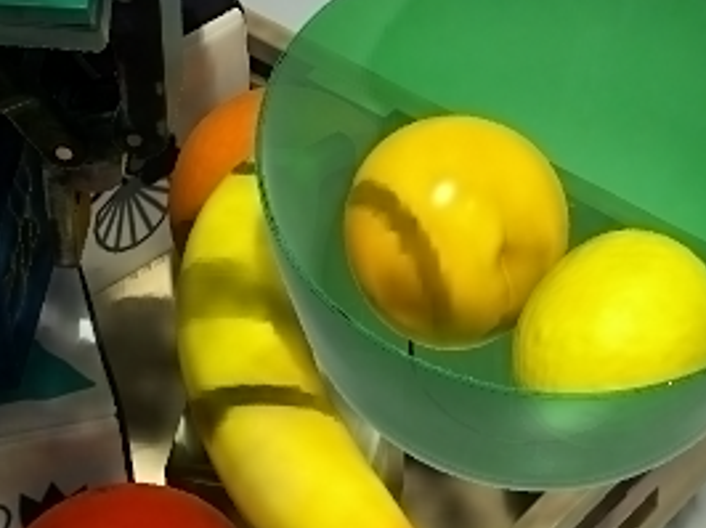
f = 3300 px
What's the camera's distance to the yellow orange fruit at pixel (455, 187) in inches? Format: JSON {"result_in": 33.9}
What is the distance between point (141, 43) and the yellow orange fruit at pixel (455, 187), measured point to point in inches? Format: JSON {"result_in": 4.3}
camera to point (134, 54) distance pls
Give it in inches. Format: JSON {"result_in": 31.2}
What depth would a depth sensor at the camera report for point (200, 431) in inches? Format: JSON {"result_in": 33.9}
